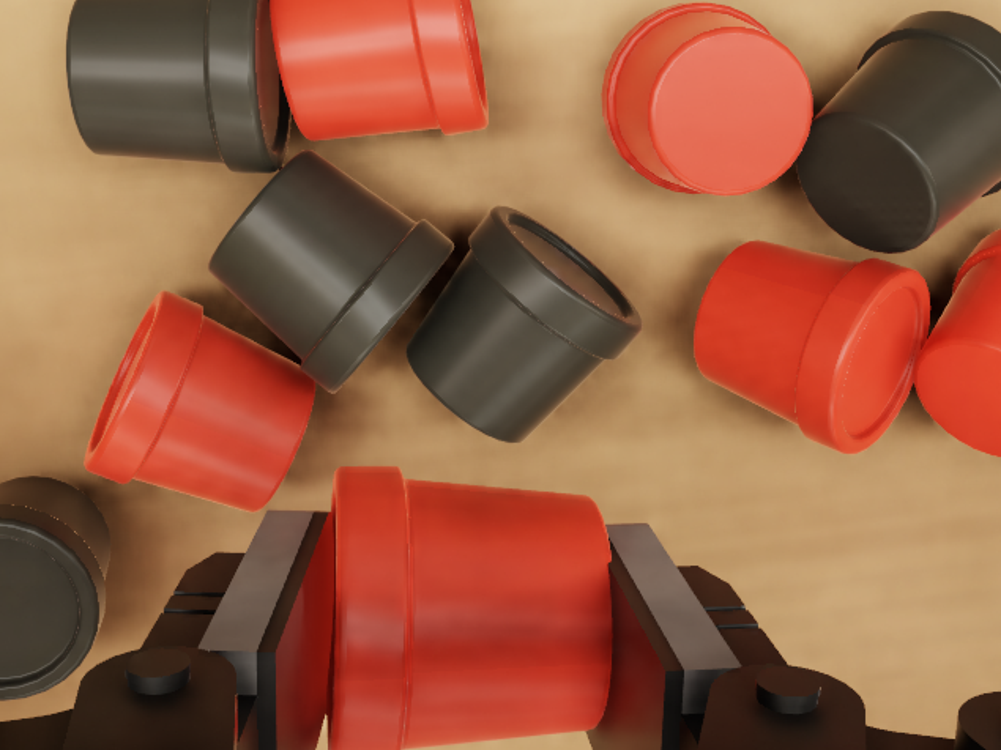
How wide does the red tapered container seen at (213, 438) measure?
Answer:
Maybe 26 millimeters.
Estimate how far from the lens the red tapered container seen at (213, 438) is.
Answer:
About 209 millimeters from the camera.
